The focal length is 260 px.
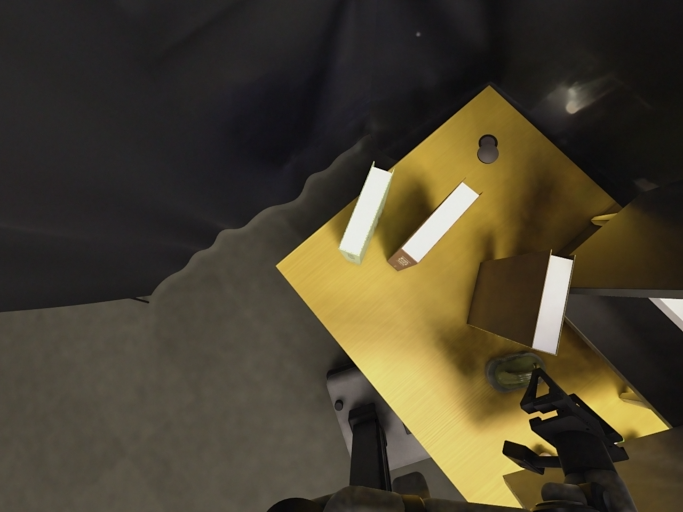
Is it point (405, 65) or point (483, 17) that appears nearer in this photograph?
point (483, 17)

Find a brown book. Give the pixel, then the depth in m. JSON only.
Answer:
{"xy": [518, 290], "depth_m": 0.501}

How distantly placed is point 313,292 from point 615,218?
2.325 ft

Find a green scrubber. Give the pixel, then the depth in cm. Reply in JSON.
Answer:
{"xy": [497, 371], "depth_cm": 64.8}

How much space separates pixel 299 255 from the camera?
0.74 m

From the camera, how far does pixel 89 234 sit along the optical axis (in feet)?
3.09

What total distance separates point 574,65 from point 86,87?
1082 millimetres

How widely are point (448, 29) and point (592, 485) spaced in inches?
38.70

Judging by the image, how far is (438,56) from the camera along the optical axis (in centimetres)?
81.2

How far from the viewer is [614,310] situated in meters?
0.54

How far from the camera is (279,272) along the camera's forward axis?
1516mm

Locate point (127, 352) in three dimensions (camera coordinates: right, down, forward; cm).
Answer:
(-125.6, 56.8, 153.9)

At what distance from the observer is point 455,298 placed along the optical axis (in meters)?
0.70

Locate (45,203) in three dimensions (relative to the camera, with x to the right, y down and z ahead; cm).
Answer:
(-82.6, -14.7, 73.3)

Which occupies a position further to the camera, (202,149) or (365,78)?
(365,78)

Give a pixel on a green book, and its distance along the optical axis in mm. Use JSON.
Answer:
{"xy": [380, 181], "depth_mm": 473}

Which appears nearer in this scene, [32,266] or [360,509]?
[360,509]

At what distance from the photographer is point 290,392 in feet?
4.73

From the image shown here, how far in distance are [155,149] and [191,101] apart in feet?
0.59

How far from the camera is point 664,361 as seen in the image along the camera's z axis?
20.72 inches
